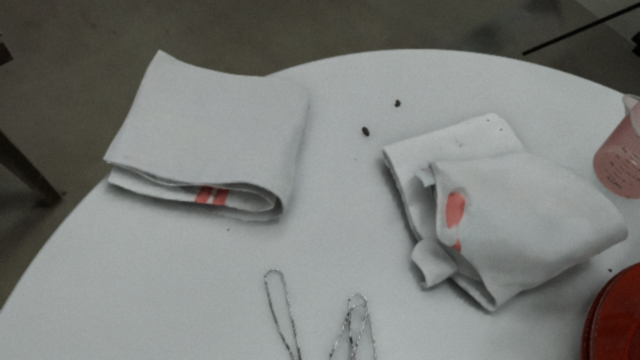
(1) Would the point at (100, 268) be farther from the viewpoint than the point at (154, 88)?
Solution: No.
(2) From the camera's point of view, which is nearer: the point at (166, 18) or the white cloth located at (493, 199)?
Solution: The white cloth located at (493, 199).
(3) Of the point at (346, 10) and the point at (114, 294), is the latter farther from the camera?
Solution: No.
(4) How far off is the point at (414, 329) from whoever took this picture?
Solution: 501 mm.
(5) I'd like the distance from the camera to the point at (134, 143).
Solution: 518 mm.
